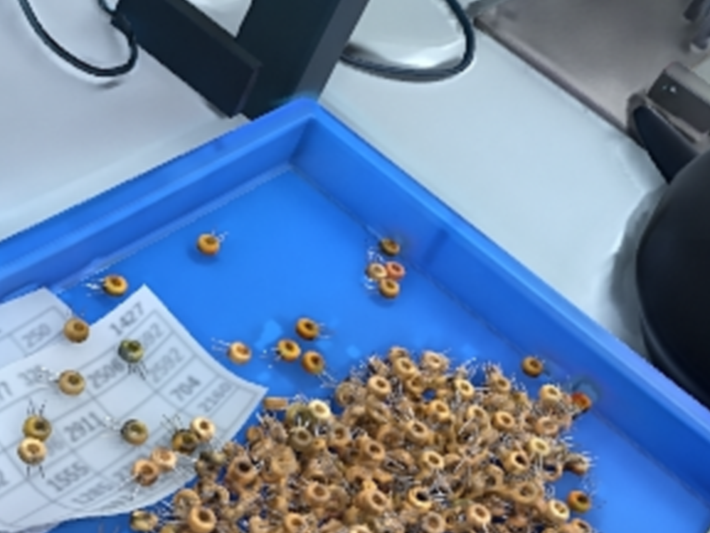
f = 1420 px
Input: depth check: the spot at (351,196) vs the spot at (72,371), which is farther
A. the spot at (351,196)
B. the spot at (72,371)
Output: A
Input: Guess how far the spot at (55,354) is from the lens.
A. 52.6 cm
B. 113.5 cm
Output: A
Input: Am I right that the spot at (188,82) is closer to the camera than the spot at (518,82), or not?
A. No
B. Yes
Output: B
Input: what depth is the spot at (536,210) at
A. 108.4 cm
B. 75.9 cm
C. 221.2 cm
D. 154.8 cm
Output: B
Input: Estimate the true distance between the spot at (536,210) and the spot at (72,371).
A. 58.2 cm
B. 32.1 cm
Output: B
Input: Let me know the depth of the spot at (565,240).
A. 49.2 cm
B. 75.0 cm
C. 114.2 cm
D. 32.3 cm
Output: B
Input: Measure the spot at (518,82) to the spot at (565,240), straight line.
A. 14.7 cm
B. 7.0 cm
Output: A
